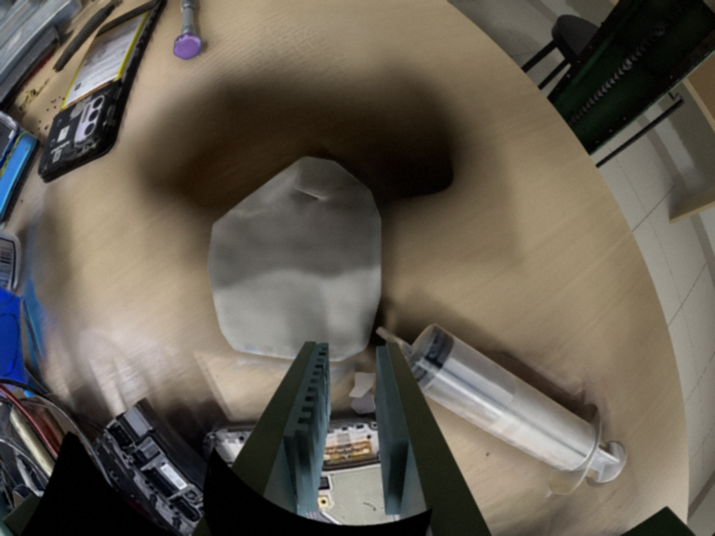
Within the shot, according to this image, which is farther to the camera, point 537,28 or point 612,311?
point 537,28

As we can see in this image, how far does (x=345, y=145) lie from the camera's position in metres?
0.124

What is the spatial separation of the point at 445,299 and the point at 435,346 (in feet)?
0.094

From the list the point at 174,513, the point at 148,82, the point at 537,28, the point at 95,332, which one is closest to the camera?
the point at 174,513

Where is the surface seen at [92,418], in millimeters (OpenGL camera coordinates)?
(-132, -75, -100)

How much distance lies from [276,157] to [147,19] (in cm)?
18.6

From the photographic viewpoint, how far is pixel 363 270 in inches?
4.16

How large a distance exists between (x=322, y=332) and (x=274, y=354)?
19mm

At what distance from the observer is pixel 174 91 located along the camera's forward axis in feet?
0.431

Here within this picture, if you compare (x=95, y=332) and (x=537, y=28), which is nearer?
(x=95, y=332)

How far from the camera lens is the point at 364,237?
4.23 inches

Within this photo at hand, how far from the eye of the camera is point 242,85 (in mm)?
131

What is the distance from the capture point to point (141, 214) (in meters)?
0.118

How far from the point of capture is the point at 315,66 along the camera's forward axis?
0.132m

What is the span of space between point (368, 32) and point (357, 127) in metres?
0.072

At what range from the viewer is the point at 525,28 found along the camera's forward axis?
1.131 m

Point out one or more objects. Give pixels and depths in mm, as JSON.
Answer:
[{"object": "black open phone", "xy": [113, 46], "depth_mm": 134}, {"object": "clear syringe", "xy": [491, 408], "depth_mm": 84}]

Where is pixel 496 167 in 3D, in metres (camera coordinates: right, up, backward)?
(0.062, 0.044, -0.123)
